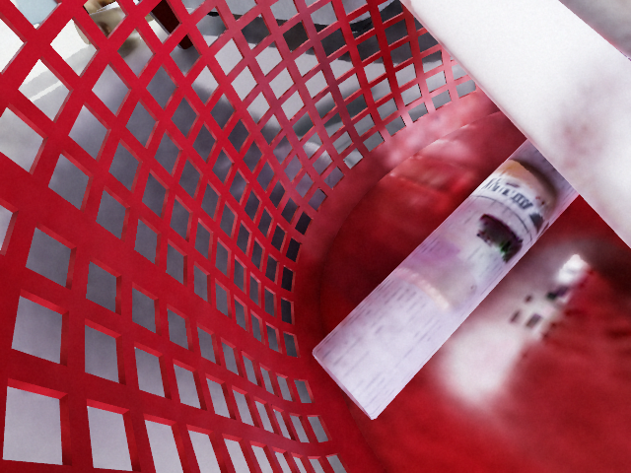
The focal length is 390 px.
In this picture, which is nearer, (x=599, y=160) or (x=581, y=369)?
(x=599, y=160)

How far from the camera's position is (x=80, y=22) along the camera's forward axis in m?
0.159

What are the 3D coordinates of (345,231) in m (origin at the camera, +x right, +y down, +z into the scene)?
(0.025, -0.005, 0.330)

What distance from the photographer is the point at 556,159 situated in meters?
0.201

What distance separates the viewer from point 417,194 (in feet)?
1.086

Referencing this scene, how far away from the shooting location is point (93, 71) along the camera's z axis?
0.161 metres

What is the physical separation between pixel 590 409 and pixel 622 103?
15.3 centimetres

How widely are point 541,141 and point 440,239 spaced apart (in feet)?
0.243

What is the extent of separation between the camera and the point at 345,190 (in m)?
0.342

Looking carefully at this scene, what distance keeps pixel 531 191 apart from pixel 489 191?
24mm

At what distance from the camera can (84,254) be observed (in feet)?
0.406

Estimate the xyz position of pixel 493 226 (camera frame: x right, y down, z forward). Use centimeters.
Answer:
(10.4, -0.6, 23.0)

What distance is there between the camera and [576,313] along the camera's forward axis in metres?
0.236

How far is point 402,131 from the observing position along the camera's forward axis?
14.13 inches

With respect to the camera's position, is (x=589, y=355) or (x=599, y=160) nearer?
(x=599, y=160)

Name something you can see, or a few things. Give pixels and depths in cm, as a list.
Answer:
- printed roll [425,314]: 21.2 cm
- large red basket [548,358]: 22.6 cm

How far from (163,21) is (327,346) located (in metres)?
0.680

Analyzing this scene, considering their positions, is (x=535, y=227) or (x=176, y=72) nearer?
(x=176, y=72)
